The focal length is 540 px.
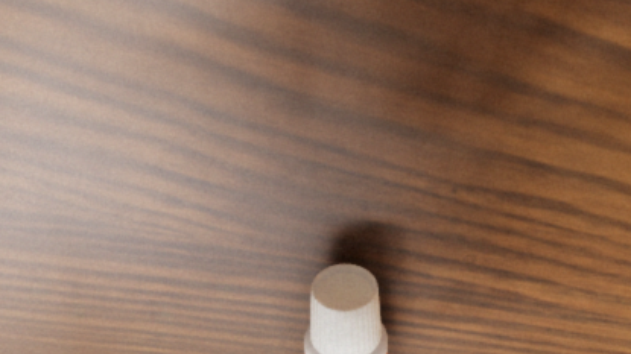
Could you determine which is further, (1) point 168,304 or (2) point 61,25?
(1) point 168,304

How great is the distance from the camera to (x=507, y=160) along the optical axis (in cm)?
11.6

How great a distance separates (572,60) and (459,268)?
0.187ft

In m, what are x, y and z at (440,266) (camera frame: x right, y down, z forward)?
(0.032, 0.023, 0.134)

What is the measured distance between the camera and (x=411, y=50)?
10.4 centimetres

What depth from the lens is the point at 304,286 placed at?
13.9 cm

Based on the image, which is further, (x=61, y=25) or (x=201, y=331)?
(x=201, y=331)

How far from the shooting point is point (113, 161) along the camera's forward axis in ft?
0.393

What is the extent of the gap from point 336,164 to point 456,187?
28 mm

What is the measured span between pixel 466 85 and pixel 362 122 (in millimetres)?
22

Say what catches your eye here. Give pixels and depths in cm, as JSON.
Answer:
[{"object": "toothpaste cap", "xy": [351, 293], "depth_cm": 12.3}]

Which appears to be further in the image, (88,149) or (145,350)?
(145,350)

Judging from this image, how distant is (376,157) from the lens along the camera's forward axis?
117 mm

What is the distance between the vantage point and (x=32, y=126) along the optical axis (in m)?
0.116

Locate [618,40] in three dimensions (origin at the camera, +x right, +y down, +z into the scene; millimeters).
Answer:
(58, -26, 101)

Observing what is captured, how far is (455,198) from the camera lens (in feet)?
0.400

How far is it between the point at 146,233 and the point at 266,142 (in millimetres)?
39

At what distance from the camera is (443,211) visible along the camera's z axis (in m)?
0.124
